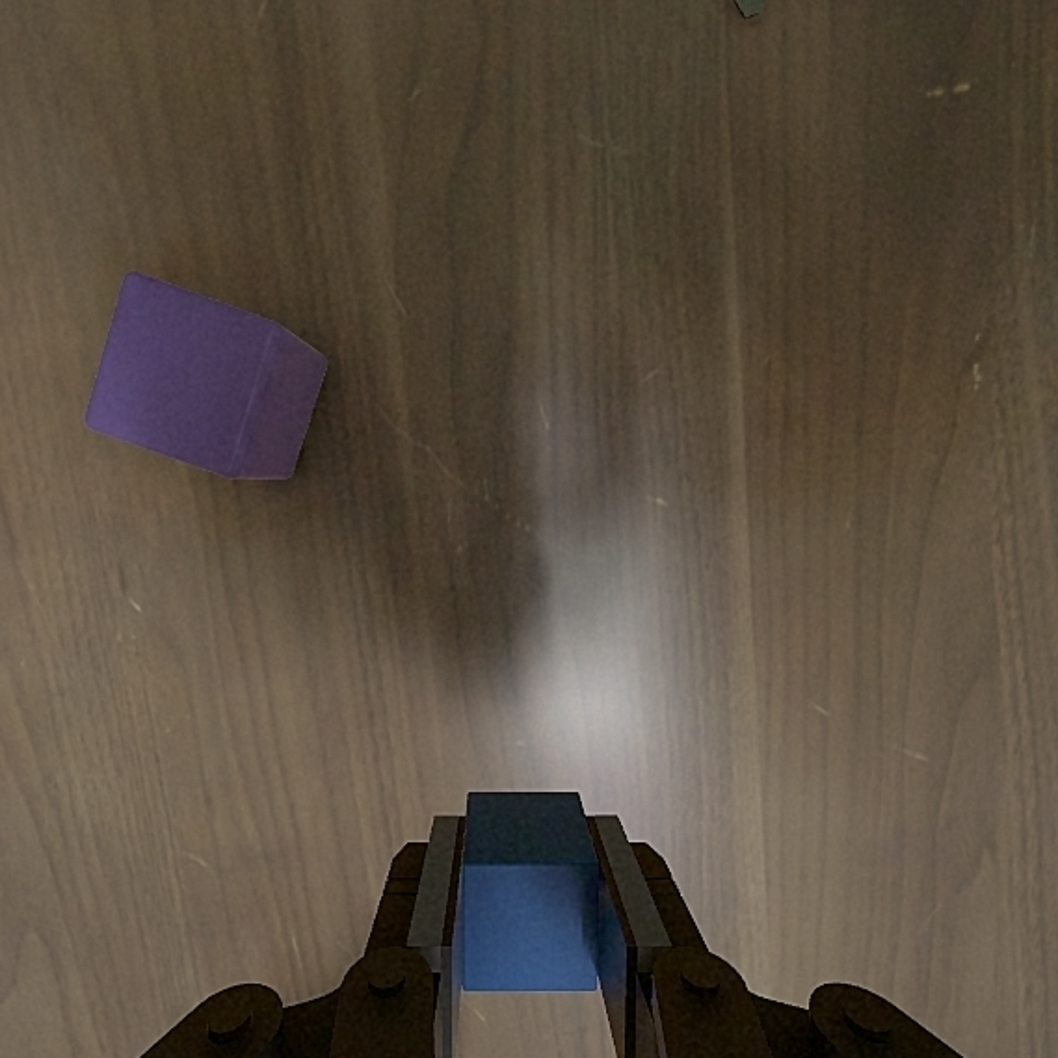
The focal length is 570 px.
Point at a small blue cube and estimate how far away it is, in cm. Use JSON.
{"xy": [543, 900], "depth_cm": 10.2}
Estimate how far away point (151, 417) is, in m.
0.142
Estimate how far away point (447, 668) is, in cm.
19.0
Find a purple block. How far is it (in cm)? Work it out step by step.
Location: (168, 365)
Edge pixels: (177, 460), (232, 307)
Size in the image = sqrt((232 - 177)**2 + (460 - 307)**2) = 163 px
Actual size ~ 4.1 cm
Depth = focal length * actual size / size in the image = 570 * 4.1 / 163 = 14.3 cm
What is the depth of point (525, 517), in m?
0.185
